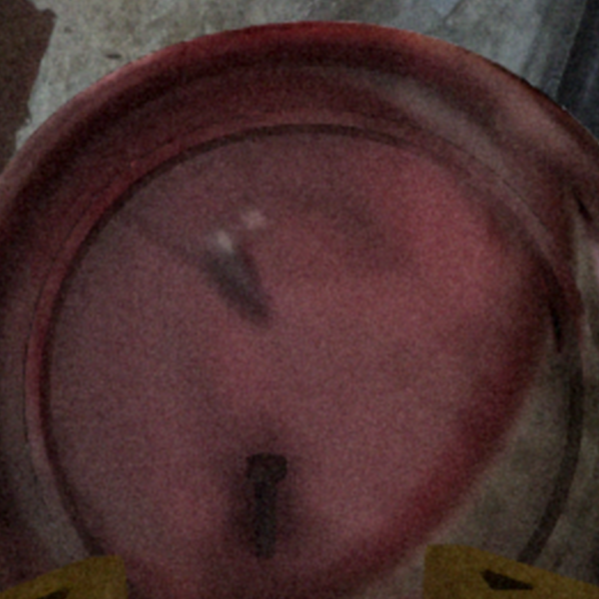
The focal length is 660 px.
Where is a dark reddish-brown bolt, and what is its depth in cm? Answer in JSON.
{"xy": [265, 542], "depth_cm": 12.9}
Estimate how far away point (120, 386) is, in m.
0.138
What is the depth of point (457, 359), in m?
0.139
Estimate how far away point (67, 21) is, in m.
0.269
